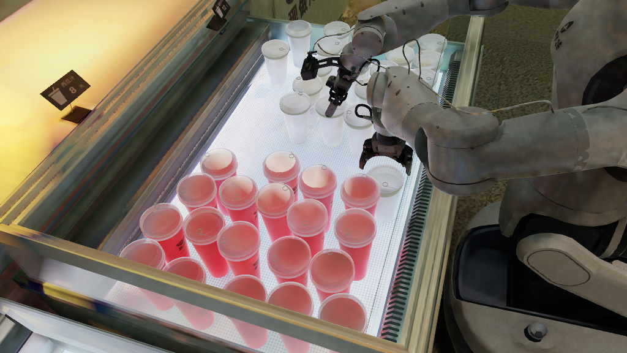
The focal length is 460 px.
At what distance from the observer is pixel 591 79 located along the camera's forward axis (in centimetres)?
75.4

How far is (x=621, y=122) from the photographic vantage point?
2.006ft

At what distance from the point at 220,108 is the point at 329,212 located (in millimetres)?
571

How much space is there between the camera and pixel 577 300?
4.216ft

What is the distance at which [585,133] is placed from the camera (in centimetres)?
61.3

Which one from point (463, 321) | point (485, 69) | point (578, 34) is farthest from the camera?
point (485, 69)

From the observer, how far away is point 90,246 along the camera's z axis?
107.2 cm

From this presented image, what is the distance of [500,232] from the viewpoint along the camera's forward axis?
1.45 metres

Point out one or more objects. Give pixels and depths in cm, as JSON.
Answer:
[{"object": "pink cup", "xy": [237, 235], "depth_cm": 96.2}, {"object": "white cup", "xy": [293, 102], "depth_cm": 131.6}, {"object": "price card stand", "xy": [60, 88], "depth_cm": 102.0}]

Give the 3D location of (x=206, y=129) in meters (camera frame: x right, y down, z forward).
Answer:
(-0.331, -0.145, 1.415)

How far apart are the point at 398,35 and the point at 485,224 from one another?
0.69 meters

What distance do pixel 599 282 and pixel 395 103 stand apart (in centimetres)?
68.4

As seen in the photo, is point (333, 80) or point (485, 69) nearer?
point (333, 80)

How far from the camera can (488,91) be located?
2.42 metres

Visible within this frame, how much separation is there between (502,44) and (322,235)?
86.96 inches

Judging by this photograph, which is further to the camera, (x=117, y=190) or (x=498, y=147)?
(x=117, y=190)

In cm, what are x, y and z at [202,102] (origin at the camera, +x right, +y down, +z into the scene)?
(-34.4, -23.0, 141.2)

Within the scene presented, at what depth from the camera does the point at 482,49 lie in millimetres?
1519
